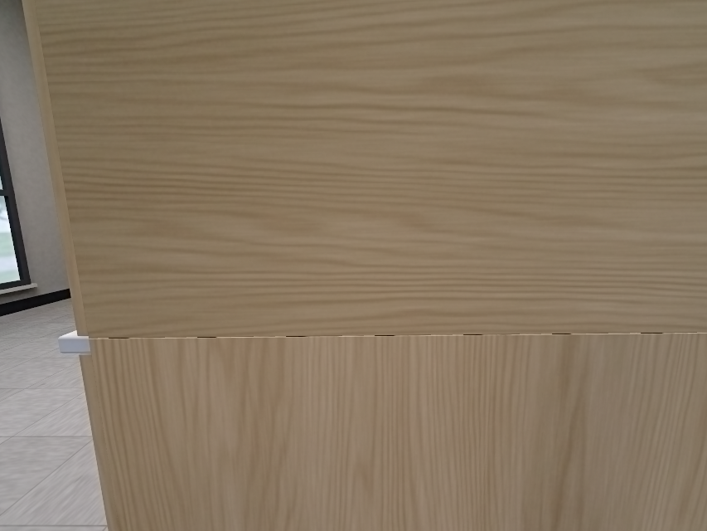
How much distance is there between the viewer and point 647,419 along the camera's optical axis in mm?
158

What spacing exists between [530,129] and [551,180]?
2.6 cm

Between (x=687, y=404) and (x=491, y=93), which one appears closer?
(x=491, y=93)

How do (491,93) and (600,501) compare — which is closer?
(491,93)

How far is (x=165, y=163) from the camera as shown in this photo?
0.14 metres

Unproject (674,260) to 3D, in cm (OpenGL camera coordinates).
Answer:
(16.1, 0.3, -14.5)

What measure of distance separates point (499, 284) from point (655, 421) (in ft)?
0.39

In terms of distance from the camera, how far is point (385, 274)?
0.485 feet

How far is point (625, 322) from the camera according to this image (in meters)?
0.15

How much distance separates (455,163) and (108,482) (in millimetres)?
266

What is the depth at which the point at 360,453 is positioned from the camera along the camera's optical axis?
16.3cm

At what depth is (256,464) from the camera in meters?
0.17

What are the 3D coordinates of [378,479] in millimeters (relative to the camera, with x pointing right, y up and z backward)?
(14, -123, -166)

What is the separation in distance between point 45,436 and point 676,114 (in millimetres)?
1680

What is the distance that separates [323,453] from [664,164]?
0.23m

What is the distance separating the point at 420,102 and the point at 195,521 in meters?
0.26

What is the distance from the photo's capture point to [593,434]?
160 millimetres

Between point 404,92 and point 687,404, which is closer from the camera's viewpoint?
point 404,92

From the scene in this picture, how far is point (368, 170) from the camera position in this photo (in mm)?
140

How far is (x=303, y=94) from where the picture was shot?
0.14 m

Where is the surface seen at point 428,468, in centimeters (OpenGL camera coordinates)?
(4.3, -11.5, -16.4)
